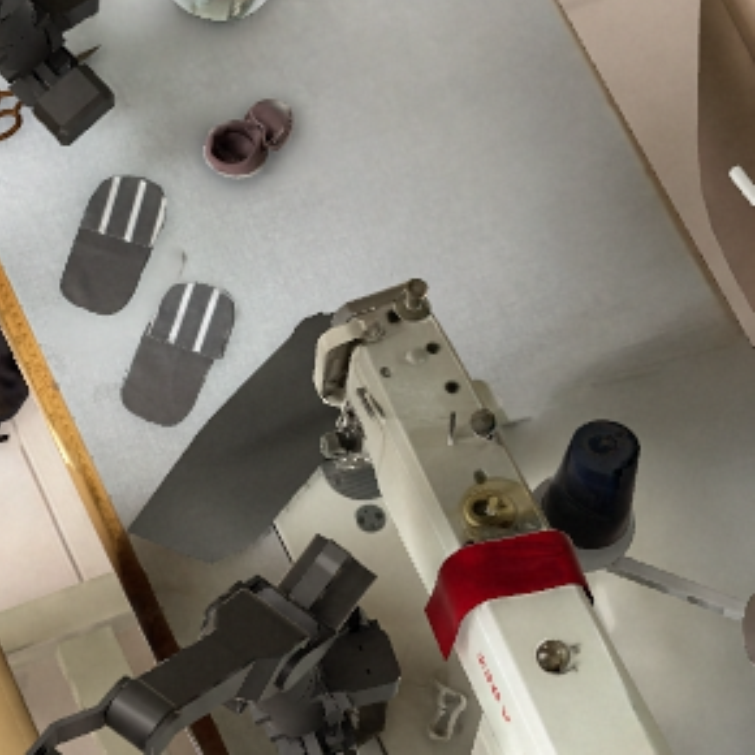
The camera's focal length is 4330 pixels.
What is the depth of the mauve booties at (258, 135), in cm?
392.8
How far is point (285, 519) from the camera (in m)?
3.547
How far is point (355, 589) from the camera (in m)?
3.226
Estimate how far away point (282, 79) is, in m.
3.778
